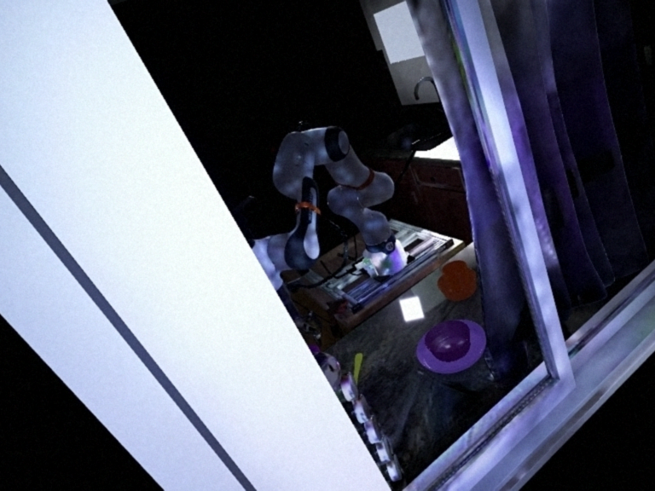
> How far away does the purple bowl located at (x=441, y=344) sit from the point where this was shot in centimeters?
I'd estimate 120.1 centimetres.
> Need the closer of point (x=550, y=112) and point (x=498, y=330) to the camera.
Point (x=550, y=112), by the look of it.
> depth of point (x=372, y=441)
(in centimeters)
81.5 centimetres from the camera.
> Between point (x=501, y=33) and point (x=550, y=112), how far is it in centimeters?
Roughly 19.3 centimetres in a straight line.
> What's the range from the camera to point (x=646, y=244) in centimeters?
Around 107.8 centimetres.
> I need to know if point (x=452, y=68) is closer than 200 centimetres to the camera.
Yes.
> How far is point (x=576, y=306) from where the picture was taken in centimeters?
About 107.4 centimetres from the camera.
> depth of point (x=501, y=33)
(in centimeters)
Close to 77.6 centimetres.
